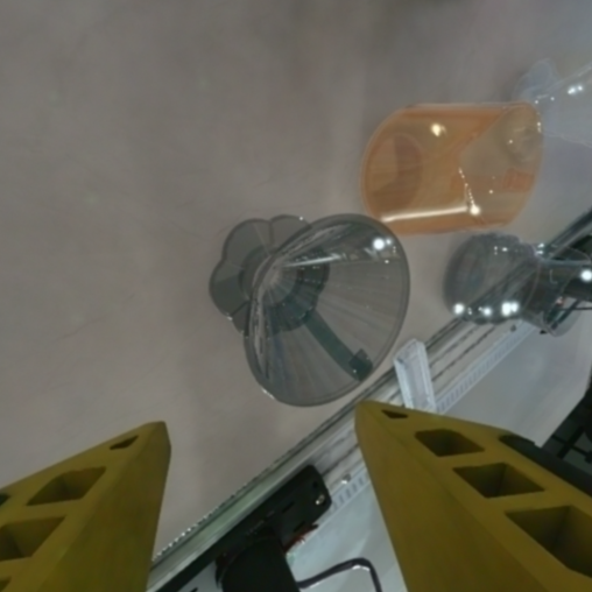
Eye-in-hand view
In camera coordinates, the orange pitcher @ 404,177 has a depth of 0.188 meters.
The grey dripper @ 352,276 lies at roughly 0.183 meters from the camera.
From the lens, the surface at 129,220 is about 0.148 meters away.
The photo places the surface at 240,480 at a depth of 0.270 meters.
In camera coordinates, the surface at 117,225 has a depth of 0.146 meters.
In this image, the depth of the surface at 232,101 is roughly 0.156 meters.
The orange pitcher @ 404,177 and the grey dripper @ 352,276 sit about 0.077 meters from each other.
